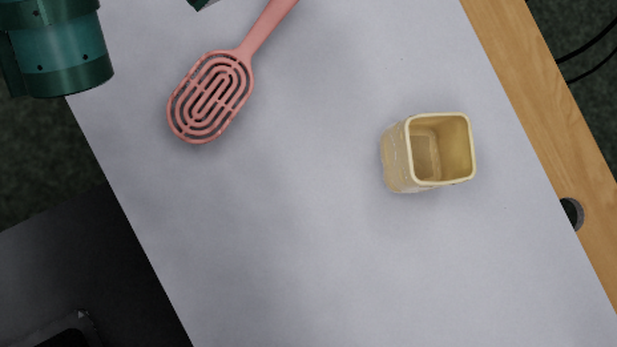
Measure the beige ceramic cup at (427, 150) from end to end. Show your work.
True span ≈ 9.1 cm
Edge pixels: (423, 113), (432, 189)
Apparent span = √((432 - 423)² + (189 - 113)²) = 77 px
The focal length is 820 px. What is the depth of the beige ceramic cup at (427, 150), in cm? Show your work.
Depth = focal length × true span / apparent span = 820 × 9.1 / 77 = 96.9 cm
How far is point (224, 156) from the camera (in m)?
0.98
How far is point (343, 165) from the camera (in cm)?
101.3
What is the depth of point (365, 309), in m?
1.00
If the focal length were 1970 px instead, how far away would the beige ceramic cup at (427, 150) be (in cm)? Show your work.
Depth = focal length × true span / apparent span = 1970 × 9.1 / 77 = 232.8 cm
